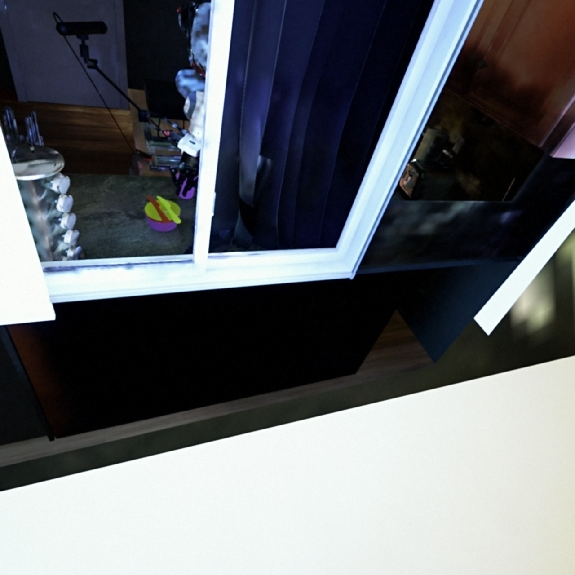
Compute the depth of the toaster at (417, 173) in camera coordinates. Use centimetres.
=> 186.7 cm.
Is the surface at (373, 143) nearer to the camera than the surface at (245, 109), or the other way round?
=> The surface at (245, 109).
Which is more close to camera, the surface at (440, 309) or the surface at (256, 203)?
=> The surface at (256, 203).
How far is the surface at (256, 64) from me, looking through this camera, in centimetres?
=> 87.9 cm.
